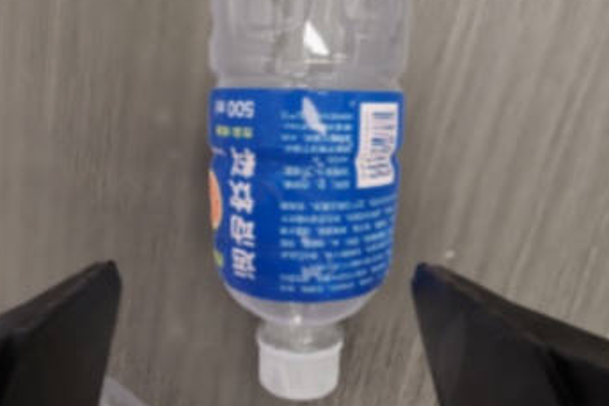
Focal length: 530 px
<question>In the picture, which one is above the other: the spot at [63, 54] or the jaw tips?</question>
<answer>The spot at [63, 54]</answer>
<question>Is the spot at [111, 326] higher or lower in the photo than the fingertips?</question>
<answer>Lower</answer>
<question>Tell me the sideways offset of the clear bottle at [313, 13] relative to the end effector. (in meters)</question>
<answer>Right: 0.013 meters</answer>
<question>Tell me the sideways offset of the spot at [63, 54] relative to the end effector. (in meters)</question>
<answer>Left: 0.087 meters</answer>
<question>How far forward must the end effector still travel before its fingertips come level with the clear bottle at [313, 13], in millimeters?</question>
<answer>48 millimeters</answer>
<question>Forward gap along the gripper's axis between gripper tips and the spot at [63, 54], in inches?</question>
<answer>4.8 inches</answer>
